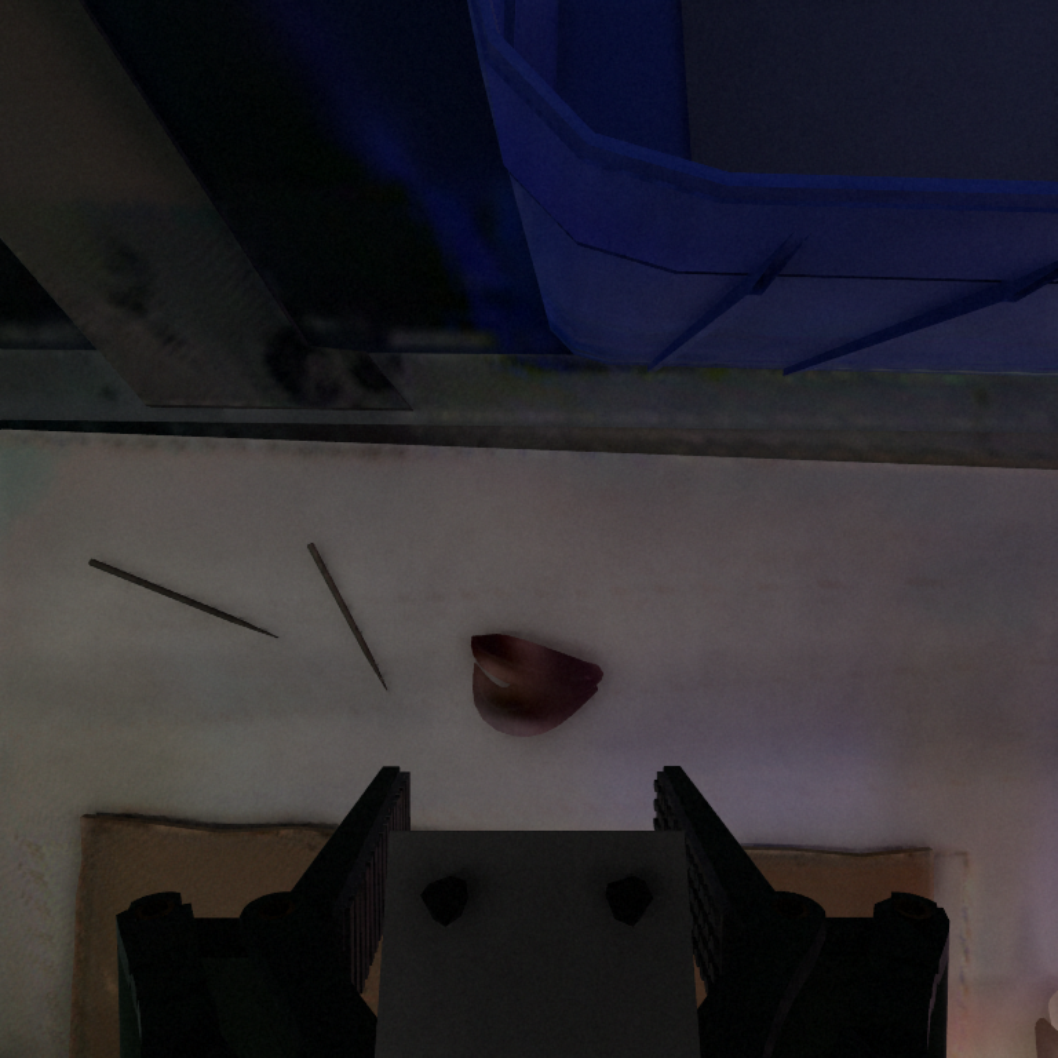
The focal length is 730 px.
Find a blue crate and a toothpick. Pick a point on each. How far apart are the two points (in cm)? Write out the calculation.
Blue crate: at (565, 92), depth ≈ 28.0 cm
Toothpick: at (123, 576), depth ≈ 27.3 cm
Offset in the image plane ≈ 24.8 cm
Depth offset = 28.0 − 27.3 = 0.7 cm
Straight-line distance = √(offset in the image plane² + depth offset²) = √(24.8² + 0.7²) = 24.8 cm
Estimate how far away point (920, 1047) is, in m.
0.090
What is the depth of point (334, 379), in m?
0.277
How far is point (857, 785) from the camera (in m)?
0.275
